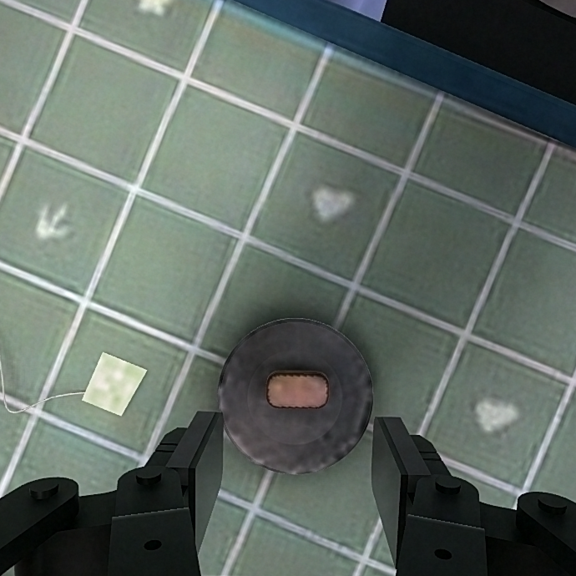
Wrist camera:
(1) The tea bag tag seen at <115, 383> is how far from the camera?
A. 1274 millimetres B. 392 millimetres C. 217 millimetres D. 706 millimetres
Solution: C
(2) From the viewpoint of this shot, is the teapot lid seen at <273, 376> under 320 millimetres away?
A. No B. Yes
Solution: B
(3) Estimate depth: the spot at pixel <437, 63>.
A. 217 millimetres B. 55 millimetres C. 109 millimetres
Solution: A
